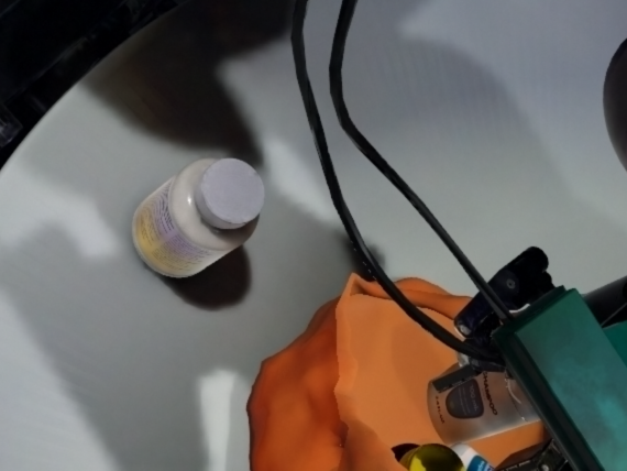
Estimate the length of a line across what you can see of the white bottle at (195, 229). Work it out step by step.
Physical span ~ 5.4 cm
Opposite edges: (163, 184), (216, 259)
Span in pixels = sqrt((216 - 163)**2 + (259 - 184)**2) = 92 px
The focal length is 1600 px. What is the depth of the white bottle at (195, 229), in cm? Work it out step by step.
Distance from the camera = focal length * physical span / span in pixels = 1600 * 5.4 / 92 = 93.9 cm
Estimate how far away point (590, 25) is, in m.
1.200
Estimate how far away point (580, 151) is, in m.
1.162
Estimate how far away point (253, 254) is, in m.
1.017
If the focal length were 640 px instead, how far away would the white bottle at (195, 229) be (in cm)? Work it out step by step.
Distance from the camera = focal length * physical span / span in pixels = 640 * 5.4 / 92 = 37.6 cm
